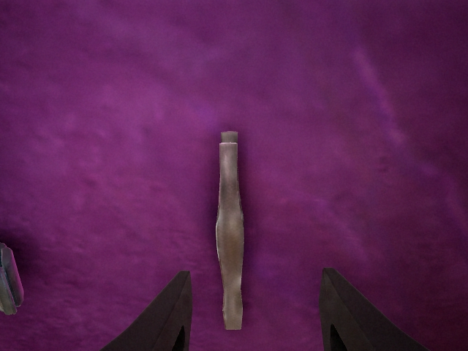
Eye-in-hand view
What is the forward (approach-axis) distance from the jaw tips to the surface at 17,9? 24 millimeters
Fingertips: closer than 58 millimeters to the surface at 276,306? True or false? true
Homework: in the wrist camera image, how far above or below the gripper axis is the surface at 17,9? 71 millimeters up
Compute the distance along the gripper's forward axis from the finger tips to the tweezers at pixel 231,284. 19 millimeters
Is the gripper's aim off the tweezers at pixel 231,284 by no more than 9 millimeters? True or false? false
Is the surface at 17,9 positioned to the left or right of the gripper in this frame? left
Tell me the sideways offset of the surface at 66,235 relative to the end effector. 65 millimeters left
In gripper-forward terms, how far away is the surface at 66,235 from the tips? 23 millimeters
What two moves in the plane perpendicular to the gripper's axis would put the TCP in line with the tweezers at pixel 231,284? 8 millimeters left, then 18 millimeters down
